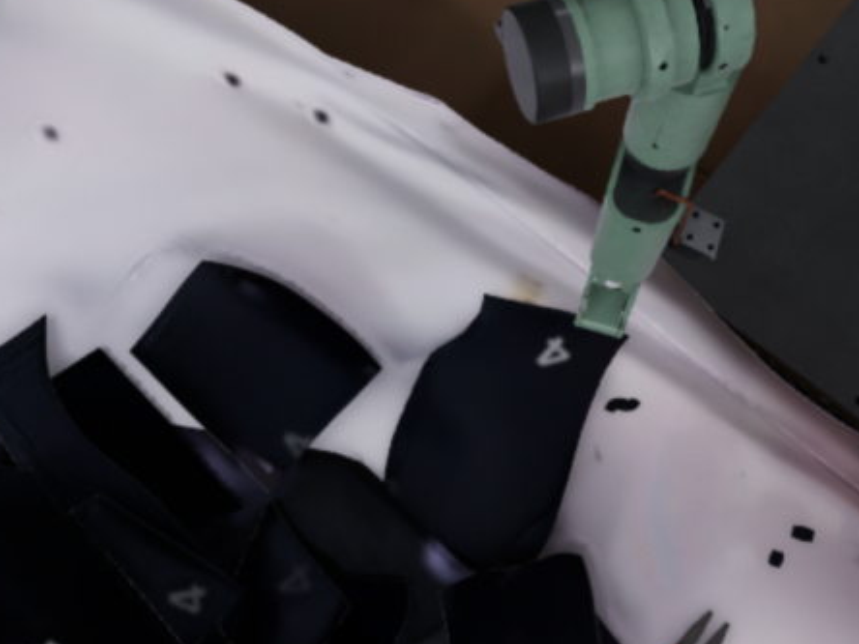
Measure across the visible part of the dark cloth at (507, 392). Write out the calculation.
Real size ~ 21.0 cm
Opposite edges: (446, 548), (542, 305)
Apparent size = sqrt((542 - 446)**2 + (548 - 305)**2) = 261 px
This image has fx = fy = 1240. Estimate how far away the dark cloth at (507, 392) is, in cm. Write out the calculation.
Distance from the camera = focal length * real size / apparent size = 1240 * 21.0 / 261 = 99.8 cm
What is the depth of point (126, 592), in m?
0.937
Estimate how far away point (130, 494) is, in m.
0.971
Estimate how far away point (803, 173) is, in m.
1.320
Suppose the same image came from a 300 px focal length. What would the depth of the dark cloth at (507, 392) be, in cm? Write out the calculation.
Distance from the camera = focal length * real size / apparent size = 300 * 21.0 / 261 = 24.1 cm
